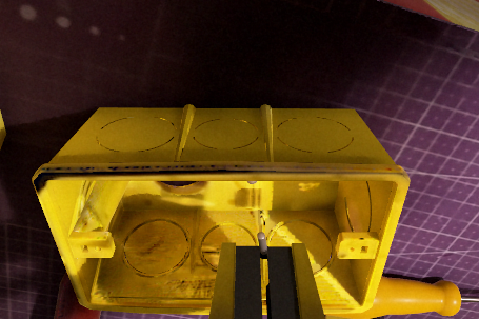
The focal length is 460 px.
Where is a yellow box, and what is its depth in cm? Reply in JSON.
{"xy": [90, 199], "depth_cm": 15.5}
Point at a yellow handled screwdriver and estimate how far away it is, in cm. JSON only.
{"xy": [421, 296], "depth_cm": 21.3}
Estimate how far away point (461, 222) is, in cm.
20.3
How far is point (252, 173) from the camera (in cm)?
12.4
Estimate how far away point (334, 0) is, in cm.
14.1
